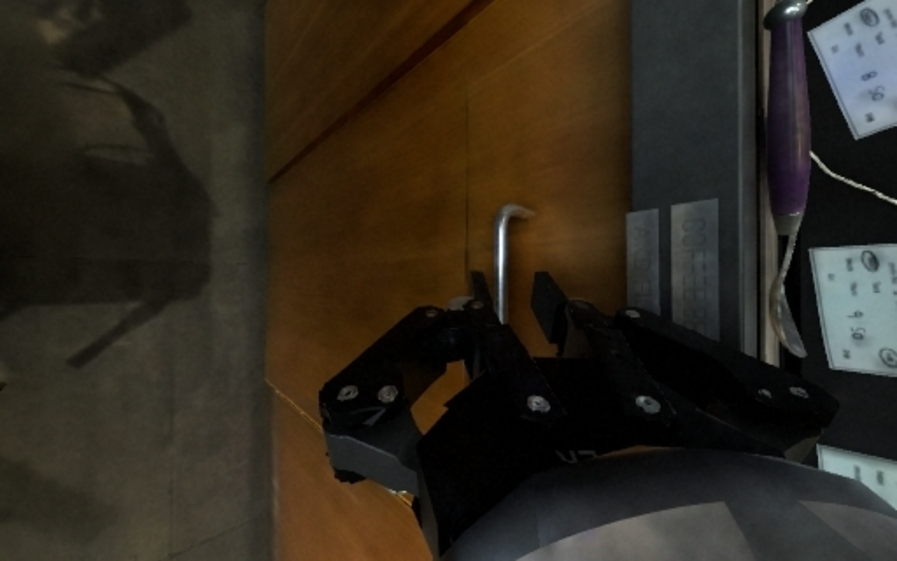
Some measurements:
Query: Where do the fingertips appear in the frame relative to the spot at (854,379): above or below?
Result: Above
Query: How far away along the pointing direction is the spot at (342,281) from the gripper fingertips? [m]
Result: 0.220 m
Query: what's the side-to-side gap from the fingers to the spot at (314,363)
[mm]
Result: Left: 227 mm
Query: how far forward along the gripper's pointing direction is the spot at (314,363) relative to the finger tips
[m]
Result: 0.230 m
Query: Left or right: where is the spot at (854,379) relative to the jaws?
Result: Right
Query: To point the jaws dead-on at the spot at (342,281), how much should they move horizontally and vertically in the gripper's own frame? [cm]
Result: Left: 16.5 cm / down: 9.0 cm
